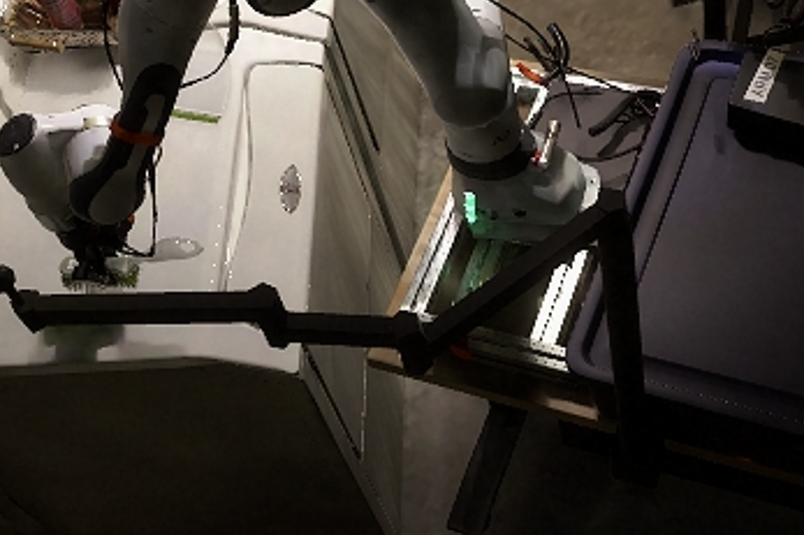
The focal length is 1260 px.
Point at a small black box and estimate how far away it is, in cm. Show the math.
Location: (791, 114)
Edges: (764, 138), (790, 61)
Size in pixels = sqrt((790 - 764)**2 + (138 - 61)**2) = 81 px
Real size ~ 11.4 cm
Depth = focal length * real size / size in pixels = 1260 * 11.4 / 81 = 177.3 cm
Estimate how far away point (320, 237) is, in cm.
213.2
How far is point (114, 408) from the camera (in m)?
2.069
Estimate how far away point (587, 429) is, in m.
1.815
